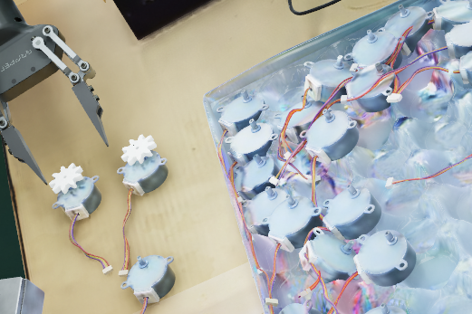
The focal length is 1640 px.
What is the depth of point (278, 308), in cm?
117.4
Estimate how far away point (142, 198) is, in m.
1.455
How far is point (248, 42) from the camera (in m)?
1.538
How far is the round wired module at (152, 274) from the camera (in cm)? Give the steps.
Real size ~ 4.1 cm
Edge pixels: (138, 299), (163, 258)
Size in the image = sqrt((163 - 138)**2 + (299 - 258)**2) = 48 px
Distance = focal length * real size / size in the image = 1640 * 4.1 / 48 = 140.1 cm
